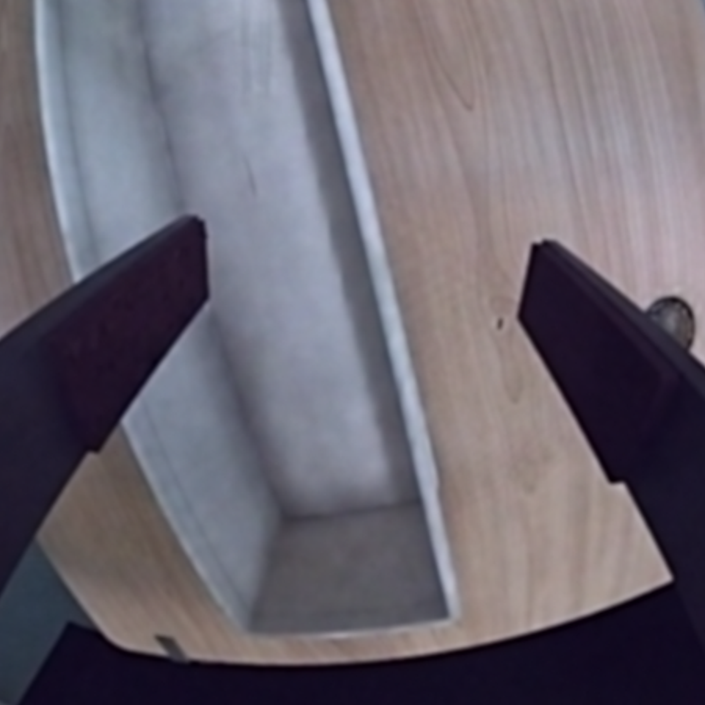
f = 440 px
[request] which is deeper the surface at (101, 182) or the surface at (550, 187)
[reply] the surface at (550, 187)
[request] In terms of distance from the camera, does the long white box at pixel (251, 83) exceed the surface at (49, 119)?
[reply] yes
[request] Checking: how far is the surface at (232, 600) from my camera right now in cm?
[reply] Its depth is about 18.0 cm.
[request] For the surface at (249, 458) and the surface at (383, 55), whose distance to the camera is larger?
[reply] The surface at (249, 458).
